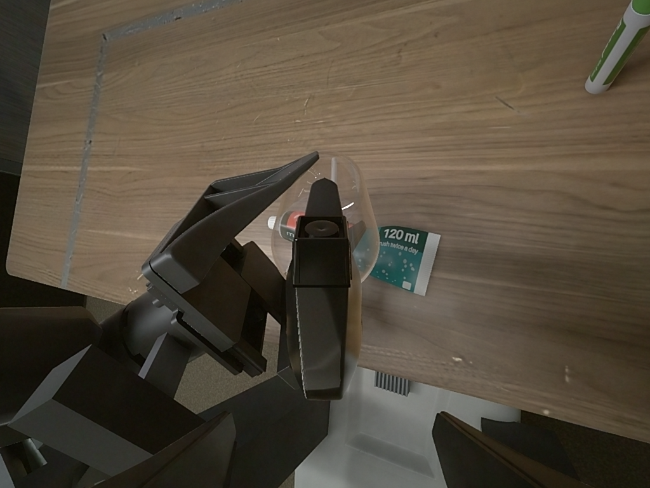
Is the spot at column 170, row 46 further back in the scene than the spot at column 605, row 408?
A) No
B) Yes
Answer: B
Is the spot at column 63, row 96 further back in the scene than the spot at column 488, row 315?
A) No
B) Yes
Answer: B
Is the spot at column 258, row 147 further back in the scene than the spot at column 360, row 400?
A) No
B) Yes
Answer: A
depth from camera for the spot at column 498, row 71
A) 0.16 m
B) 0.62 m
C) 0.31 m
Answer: C
